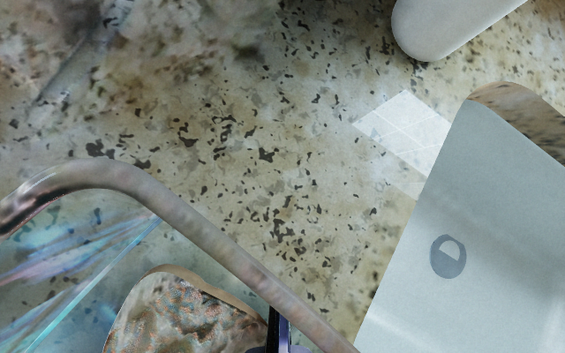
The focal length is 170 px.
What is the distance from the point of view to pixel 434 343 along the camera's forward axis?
39.7 centimetres

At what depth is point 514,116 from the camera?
8.21 inches

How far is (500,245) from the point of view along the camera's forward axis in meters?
0.449

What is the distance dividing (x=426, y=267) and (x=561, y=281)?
42.0 cm

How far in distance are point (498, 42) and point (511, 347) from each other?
750mm

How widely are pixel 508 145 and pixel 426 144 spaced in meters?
0.223

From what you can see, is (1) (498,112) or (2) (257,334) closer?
(2) (257,334)

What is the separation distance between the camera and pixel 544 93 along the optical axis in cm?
18.2

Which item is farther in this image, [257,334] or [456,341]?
[456,341]

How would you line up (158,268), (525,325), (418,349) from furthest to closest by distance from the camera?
(525,325) → (418,349) → (158,268)

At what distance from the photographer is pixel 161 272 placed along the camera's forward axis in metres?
0.095

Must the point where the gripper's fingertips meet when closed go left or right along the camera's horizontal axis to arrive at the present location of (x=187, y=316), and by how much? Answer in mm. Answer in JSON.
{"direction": "left", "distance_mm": 51}

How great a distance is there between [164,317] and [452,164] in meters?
0.478

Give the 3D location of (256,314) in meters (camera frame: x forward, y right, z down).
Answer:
(0.106, -0.017, 0.088)

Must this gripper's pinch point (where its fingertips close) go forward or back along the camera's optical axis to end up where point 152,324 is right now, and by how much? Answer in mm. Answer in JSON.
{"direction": "back", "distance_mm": 18}

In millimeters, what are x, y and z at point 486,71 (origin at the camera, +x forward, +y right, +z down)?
(171, 211, -109)

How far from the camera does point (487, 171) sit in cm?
30.2

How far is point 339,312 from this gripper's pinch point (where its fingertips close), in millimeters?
53

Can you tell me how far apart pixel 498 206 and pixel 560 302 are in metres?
0.416

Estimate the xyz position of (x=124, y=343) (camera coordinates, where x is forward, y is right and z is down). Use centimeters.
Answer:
(8.9, -8.5, 9.0)

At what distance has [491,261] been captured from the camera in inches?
17.50

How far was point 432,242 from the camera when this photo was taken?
16.59 inches

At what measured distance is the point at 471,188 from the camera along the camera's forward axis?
1.170ft

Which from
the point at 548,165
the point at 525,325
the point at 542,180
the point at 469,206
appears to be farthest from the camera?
the point at 525,325

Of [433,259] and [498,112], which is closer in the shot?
[498,112]

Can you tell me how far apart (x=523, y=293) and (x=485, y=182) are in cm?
42.9

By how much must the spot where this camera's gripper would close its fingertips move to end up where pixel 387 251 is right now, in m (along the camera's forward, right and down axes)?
(0.029, 0.092, -0.030)
